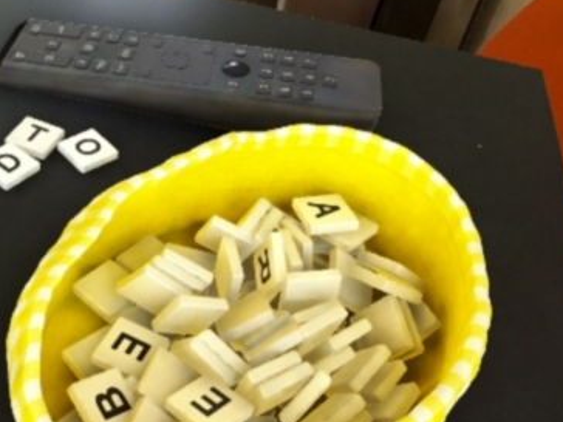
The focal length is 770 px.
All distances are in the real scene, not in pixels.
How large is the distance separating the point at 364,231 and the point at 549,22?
1.778ft

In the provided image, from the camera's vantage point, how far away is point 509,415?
10.87 inches

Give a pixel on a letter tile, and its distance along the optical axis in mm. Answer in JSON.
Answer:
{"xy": [282, 345], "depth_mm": 239}

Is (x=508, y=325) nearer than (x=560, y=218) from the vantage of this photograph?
Yes

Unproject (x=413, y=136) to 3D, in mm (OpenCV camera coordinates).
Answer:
(62, -36, 380)

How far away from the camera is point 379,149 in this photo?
0.28 meters

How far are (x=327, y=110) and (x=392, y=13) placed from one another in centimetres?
139.7

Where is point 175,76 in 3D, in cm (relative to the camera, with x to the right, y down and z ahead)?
(-4.7, -6.0, 33.9)

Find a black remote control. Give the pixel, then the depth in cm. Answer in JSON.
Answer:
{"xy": [291, 95], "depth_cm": 33.8}

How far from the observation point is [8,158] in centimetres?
30.2

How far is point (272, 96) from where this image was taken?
33.7cm

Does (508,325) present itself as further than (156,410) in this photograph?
Yes

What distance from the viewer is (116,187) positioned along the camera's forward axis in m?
0.24

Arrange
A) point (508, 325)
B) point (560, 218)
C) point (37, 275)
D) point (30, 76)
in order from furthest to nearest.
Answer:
point (560, 218)
point (30, 76)
point (508, 325)
point (37, 275)

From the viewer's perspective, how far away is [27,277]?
0.881ft

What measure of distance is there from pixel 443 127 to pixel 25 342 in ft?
0.83

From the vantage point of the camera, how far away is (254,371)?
22.8cm

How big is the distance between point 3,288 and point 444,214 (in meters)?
0.15

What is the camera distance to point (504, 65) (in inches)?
17.60
